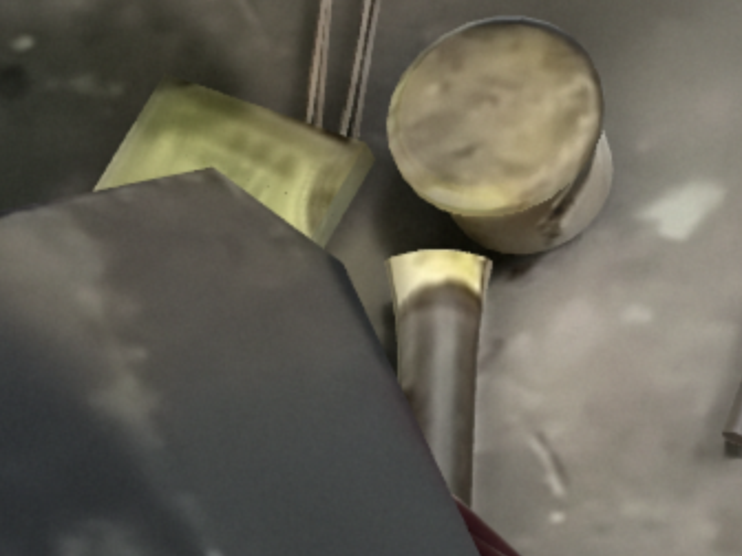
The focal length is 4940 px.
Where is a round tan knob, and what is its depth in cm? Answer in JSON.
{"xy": [467, 104], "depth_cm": 72.3}
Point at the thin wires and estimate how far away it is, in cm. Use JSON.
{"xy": [321, 45], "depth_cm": 76.0}
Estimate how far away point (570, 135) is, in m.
0.72
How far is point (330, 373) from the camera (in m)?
0.70
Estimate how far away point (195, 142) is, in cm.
75.3
